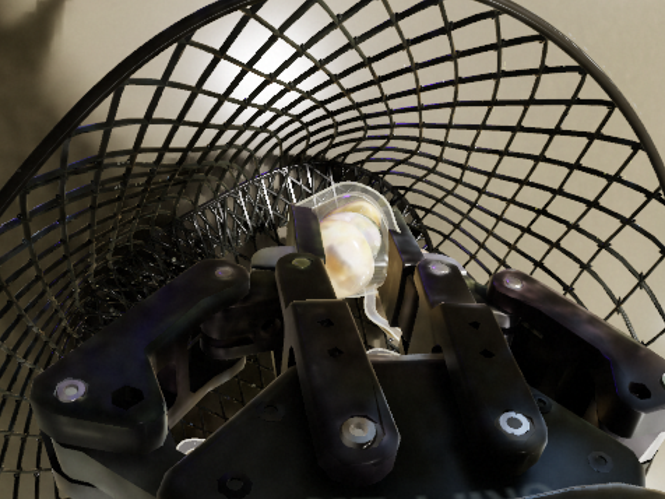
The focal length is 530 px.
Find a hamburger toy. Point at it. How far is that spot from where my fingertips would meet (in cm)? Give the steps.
Where the fingertips would meet: pixel (341, 234), depth ≈ 17.1 cm
Hamburger toy: pixel (363, 270), depth ≈ 14.5 cm
Forward = object depth − fingertip depth = 14.5 − 17.1 = -2.6 cm
Right of the fingertips ≈ 0.3 cm
Down from the fingertips ≈ 0.9 cm
Distance = √(forward² + right² + down²) = √((-2.6)² + 0.3² + 0.9²) = 2.8 cm
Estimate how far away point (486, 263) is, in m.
0.214
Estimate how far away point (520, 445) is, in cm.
6.8
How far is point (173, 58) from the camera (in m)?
0.089
